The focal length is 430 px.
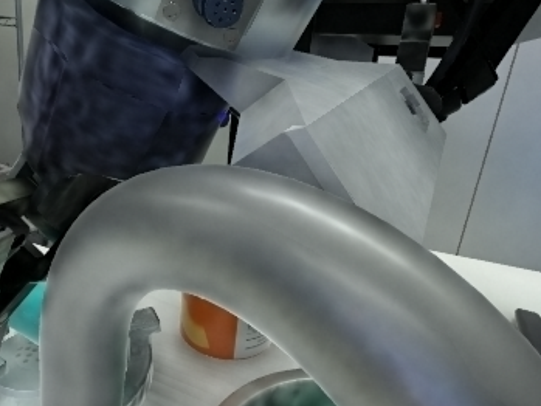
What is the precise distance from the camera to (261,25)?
0.11 meters

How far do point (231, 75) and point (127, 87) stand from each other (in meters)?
0.03

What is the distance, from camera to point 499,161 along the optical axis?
159.3 centimetres

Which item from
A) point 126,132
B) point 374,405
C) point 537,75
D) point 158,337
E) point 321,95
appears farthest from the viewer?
point 537,75

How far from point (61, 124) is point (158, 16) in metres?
0.05

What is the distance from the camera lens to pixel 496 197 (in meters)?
1.63

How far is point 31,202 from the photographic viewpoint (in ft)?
0.43

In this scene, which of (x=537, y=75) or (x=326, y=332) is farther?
(x=537, y=75)

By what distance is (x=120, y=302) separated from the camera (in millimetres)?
73

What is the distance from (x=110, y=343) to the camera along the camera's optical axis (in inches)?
3.25

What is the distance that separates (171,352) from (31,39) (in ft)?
0.68

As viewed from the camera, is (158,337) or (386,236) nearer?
(386,236)

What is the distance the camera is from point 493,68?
0.20 m

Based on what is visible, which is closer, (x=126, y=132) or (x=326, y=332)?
(x=326, y=332)

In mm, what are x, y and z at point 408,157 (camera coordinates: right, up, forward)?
(35, 12, 123)

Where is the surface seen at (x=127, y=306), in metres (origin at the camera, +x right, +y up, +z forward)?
(-0.027, -0.019, 0.076)

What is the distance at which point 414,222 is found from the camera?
0.10 meters

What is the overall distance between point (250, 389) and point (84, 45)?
0.20 metres

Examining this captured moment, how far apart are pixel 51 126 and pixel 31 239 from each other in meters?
1.28

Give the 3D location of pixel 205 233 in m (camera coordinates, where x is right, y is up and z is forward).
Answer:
(-0.008, -0.004, 0.051)

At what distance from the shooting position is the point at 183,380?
246 millimetres

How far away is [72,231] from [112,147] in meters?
0.06

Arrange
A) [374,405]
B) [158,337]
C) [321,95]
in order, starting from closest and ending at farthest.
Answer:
[374,405] < [321,95] < [158,337]
